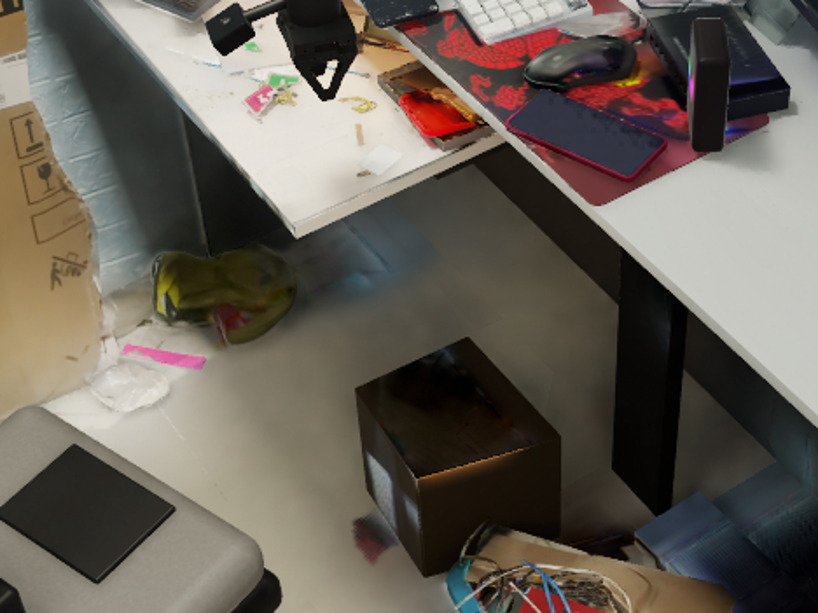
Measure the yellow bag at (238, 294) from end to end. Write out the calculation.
Physical span ≈ 23.9 cm
Opposite edges: (152, 304), (296, 288)
Span in the image = √((296 - 152)² + (304 - 288)²) = 145 px
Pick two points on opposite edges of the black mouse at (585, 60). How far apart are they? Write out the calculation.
Physical span ≈ 12.3 cm
Opposite edges: (524, 71), (637, 52)
Span in the image = √((637 - 524)² + (71 - 52)²) = 115 px
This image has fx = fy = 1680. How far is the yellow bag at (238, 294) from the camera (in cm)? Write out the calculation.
Distance = focal length · physical span / span in the image = 1680 · 23.9 / 145 = 276.9 cm
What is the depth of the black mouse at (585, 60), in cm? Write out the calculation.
Distance = focal length · physical span / span in the image = 1680 · 12.3 / 115 = 179.7 cm
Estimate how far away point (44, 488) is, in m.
2.315
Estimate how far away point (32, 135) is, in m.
2.457
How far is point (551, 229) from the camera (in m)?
2.961
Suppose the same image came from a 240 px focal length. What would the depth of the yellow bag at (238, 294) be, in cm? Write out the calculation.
Distance = focal length · physical span / span in the image = 240 · 23.9 / 145 = 39.6 cm
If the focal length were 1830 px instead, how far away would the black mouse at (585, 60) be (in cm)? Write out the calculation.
Distance = focal length · physical span / span in the image = 1830 · 12.3 / 115 = 195.7 cm
